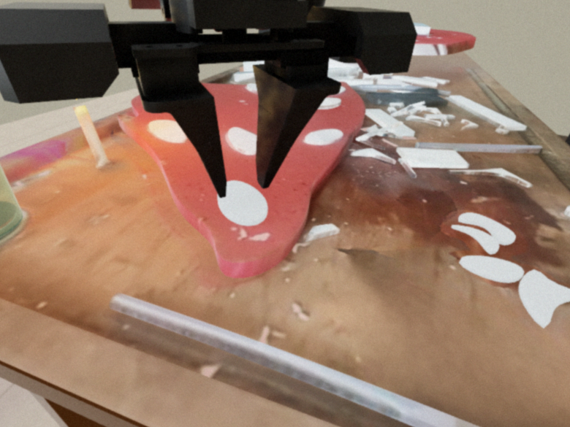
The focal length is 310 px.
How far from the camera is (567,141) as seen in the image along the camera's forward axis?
51.2 cm

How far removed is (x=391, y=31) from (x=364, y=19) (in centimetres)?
1.6

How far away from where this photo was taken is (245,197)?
0.210 m

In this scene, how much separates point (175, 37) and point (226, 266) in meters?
0.114

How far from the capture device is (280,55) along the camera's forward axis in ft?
0.511

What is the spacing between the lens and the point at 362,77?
1.899 feet

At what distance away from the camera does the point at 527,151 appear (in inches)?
13.02

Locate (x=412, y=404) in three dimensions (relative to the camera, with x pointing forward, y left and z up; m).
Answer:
(0.118, -0.048, -0.071)

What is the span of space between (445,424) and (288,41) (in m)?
0.172

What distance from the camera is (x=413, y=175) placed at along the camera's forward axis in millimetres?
280

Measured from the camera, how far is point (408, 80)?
0.580 meters

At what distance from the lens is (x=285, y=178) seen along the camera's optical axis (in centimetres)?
24.3

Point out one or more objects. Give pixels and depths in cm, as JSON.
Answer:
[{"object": "white scrap", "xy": [320, 233], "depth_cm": 20.5}, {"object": "offcut", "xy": [486, 240], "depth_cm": 20.6}, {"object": "clear plastic rod", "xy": [341, 383], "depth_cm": 12.3}, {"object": "small square white block", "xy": [450, 161], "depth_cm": 30.0}]

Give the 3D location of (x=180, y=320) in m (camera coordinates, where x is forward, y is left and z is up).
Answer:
(0.143, 0.048, -0.049)

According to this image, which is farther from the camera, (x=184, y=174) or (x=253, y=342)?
(x=184, y=174)

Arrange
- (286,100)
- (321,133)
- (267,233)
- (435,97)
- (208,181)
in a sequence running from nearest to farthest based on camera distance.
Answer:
1. (286,100)
2. (267,233)
3. (208,181)
4. (321,133)
5. (435,97)

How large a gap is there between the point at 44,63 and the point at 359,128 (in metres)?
0.323

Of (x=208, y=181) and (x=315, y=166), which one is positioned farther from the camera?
(x=315, y=166)
